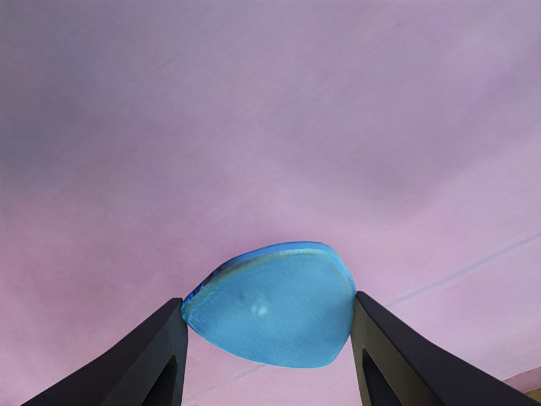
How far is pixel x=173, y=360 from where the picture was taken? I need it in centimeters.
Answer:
Depth: 10.1 cm.
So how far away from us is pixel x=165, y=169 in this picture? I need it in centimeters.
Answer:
Depth: 12.3 cm.
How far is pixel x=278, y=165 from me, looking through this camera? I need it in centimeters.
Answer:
Looks like 12.3 cm.
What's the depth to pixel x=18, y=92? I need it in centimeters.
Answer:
Estimated at 10.9 cm.
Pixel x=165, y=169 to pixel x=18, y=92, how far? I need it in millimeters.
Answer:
Close to 42 mm.
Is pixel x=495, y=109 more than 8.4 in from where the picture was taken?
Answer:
No
